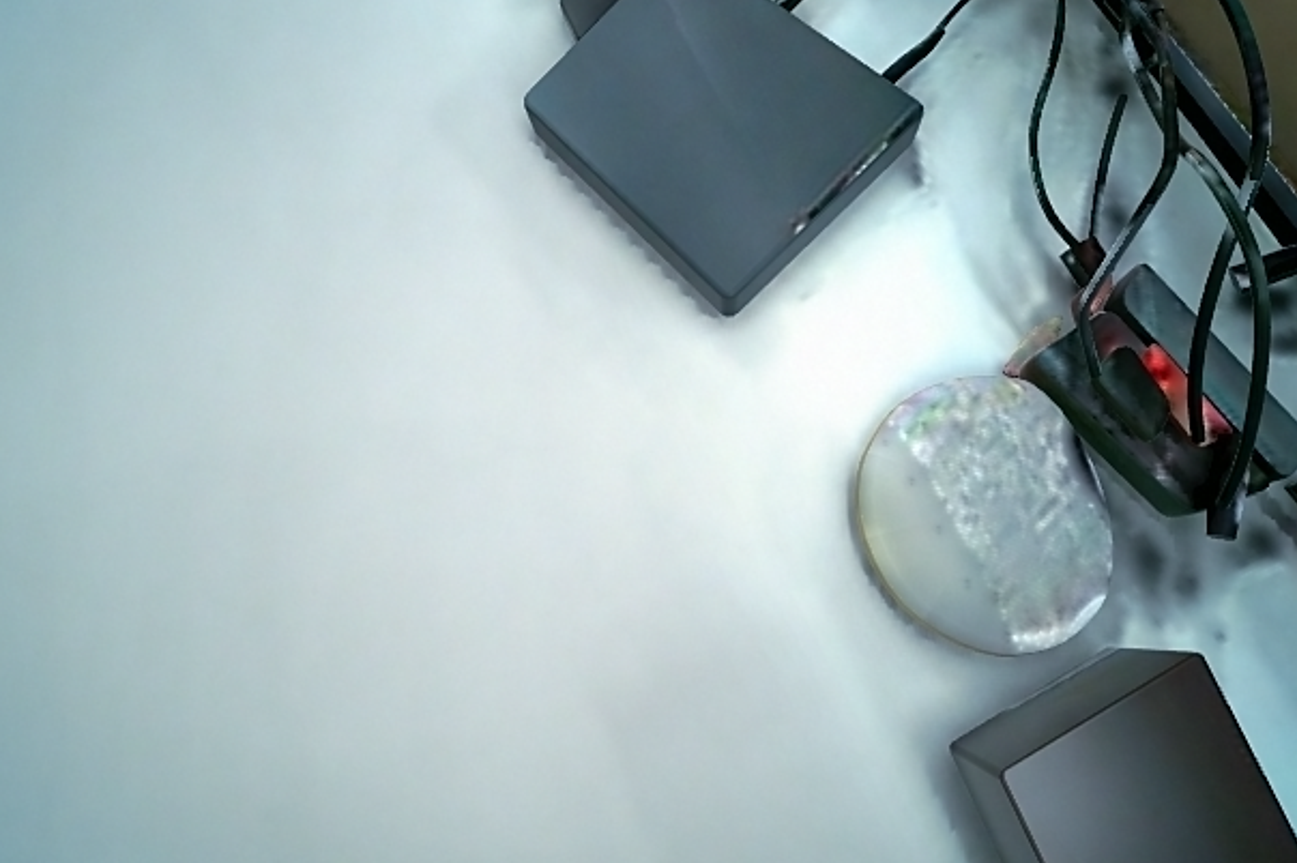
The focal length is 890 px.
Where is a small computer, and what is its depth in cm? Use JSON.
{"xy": [707, 125], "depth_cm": 41.2}
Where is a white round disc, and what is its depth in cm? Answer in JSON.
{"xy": [995, 518], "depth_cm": 35.9}
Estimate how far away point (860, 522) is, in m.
0.378
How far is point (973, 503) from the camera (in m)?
0.361
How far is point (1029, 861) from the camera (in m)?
0.304
